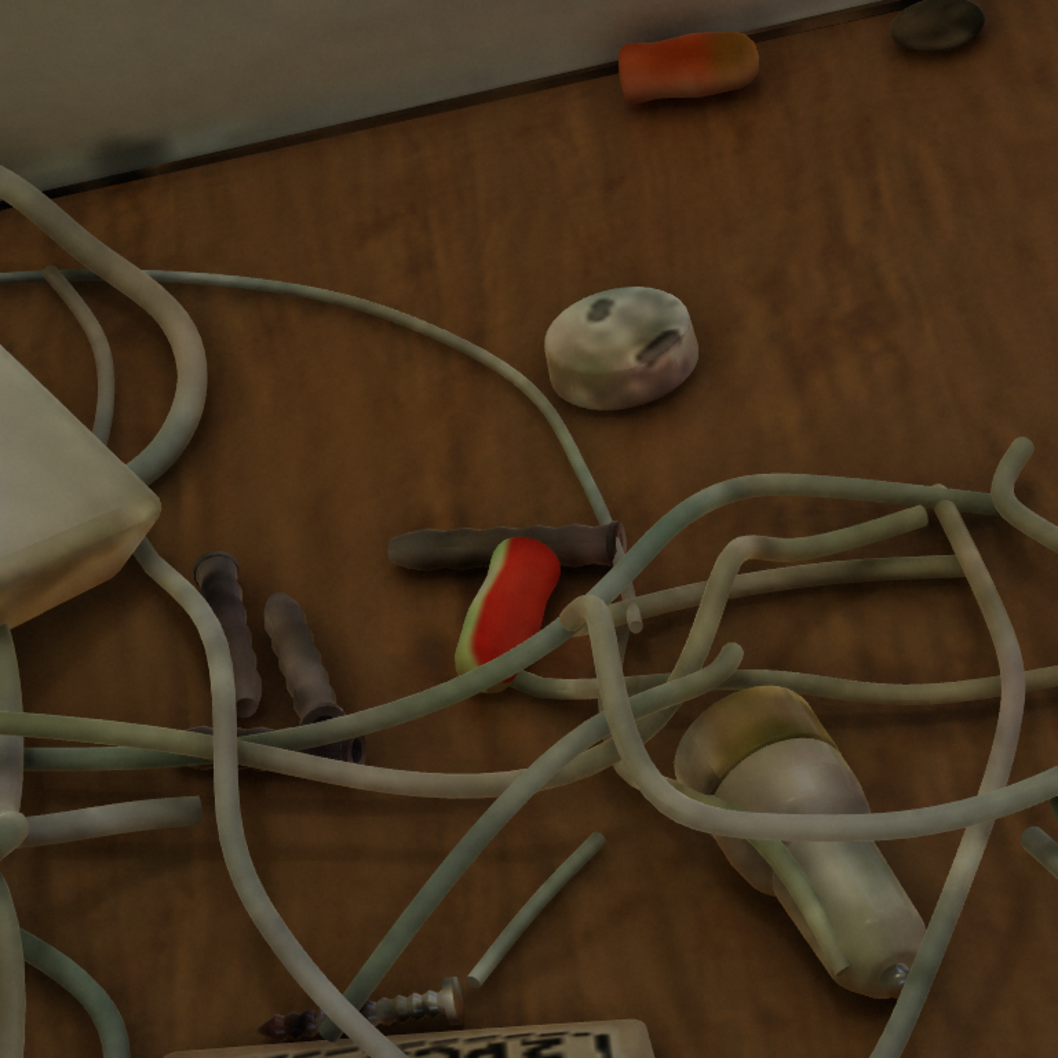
**Planning a pinch grasp on the ear plug located at (725,68): how wide is it? A rough figure will do. Tell me briefly.**
0.01 metres

**Determine whether the off-white disc located at (635,335) is narrower than 0.05 metres. (yes/no)**
yes

**How far do you reckon the ear plug located at (725,68) is from the dark rod located at (424,553)? A rough figure will do. Tell me briefly.**
Roughly 0.14 metres in a straight line.

**Depth estimate for the dark rod located at (424,553), please. A rough figure will do. Tell me briefly.**
Around 0.70 metres.

